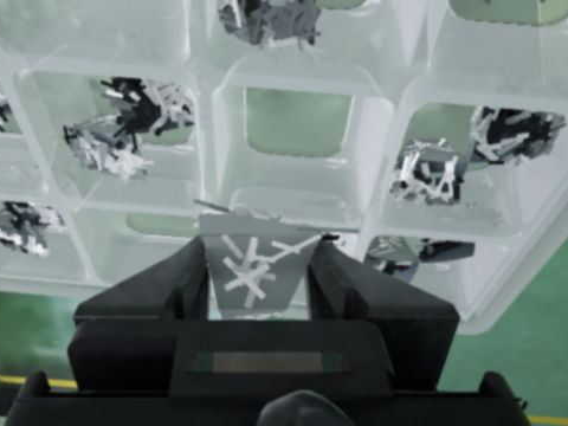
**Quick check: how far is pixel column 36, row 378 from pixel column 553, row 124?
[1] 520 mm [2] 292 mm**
2

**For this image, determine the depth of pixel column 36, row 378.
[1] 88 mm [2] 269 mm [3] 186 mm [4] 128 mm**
1

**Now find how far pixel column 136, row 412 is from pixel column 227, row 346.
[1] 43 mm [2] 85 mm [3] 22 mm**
3

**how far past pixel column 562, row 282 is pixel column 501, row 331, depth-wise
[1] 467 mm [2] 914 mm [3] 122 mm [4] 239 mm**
4

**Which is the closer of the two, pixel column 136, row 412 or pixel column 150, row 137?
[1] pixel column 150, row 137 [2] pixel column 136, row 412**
2

